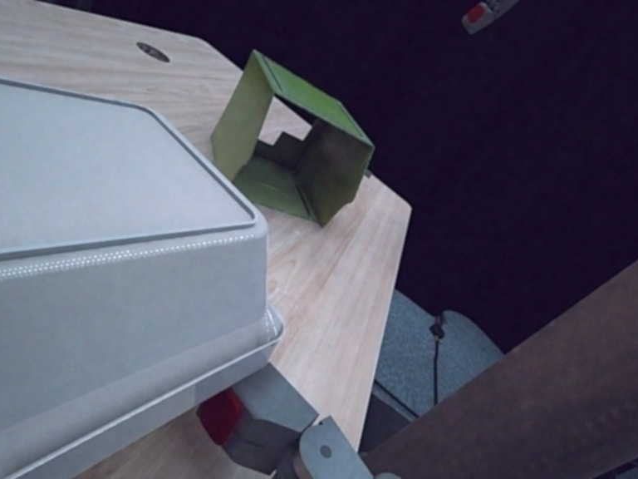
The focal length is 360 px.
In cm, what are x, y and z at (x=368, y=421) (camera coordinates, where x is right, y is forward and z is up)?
(10.8, 77.0, -39.2)

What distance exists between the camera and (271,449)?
0.567ft

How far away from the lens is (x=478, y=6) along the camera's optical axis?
677 millimetres

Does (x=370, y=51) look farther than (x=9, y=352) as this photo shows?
Yes

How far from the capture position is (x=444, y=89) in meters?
1.426

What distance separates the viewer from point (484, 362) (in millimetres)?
1807

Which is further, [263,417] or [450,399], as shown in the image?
[450,399]

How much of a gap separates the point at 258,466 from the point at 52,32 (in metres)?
0.540

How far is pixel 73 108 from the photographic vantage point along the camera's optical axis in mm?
173

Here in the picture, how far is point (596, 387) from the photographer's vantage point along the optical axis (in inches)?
13.83

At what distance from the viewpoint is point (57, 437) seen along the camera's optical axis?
11.2 cm

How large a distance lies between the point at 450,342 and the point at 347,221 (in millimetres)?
1469

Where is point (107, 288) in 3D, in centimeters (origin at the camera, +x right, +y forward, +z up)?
(-6.5, 11.6, -1.5)

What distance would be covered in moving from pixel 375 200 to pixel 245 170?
304 mm

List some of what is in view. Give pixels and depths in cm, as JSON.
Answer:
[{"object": "green storage box", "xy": [284, 166], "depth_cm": 55.5}]

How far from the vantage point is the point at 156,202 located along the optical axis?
0.148 meters

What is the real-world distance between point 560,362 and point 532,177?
4.369 ft

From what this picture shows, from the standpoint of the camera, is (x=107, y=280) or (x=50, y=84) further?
(x=50, y=84)
